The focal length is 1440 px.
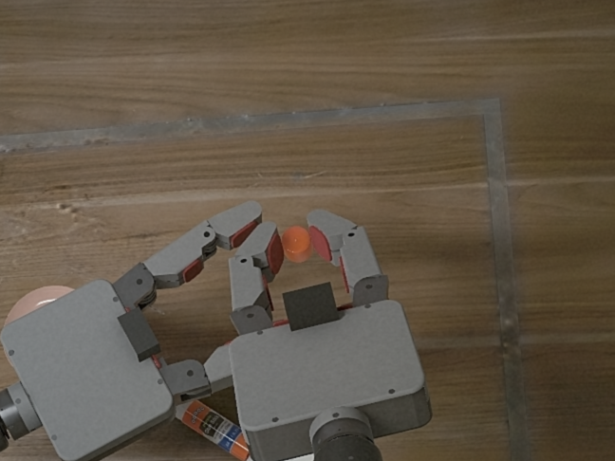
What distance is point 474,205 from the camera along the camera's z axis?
60.33 inches

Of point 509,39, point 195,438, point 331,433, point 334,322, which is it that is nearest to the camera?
point 331,433

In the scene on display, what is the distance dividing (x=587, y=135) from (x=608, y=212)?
9.1 cm

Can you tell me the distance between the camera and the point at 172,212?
61.37 inches

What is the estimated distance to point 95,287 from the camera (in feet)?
4.34

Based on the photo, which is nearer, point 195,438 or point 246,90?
point 195,438

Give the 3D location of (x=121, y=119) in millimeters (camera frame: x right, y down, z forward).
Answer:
(-206, -123, 1600)

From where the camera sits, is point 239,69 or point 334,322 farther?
point 239,69

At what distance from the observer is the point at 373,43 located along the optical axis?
1604 millimetres

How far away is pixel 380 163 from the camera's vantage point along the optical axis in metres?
1.56

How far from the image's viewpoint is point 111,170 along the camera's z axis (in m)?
1.58

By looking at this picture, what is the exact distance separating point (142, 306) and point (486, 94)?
1.539 feet

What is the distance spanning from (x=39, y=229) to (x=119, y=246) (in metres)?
0.09

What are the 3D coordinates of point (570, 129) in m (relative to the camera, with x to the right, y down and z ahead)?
(0.283, -0.108, 1.551)

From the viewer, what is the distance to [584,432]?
1445 mm

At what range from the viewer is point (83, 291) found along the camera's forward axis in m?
1.32

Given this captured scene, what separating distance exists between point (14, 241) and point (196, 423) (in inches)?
11.68
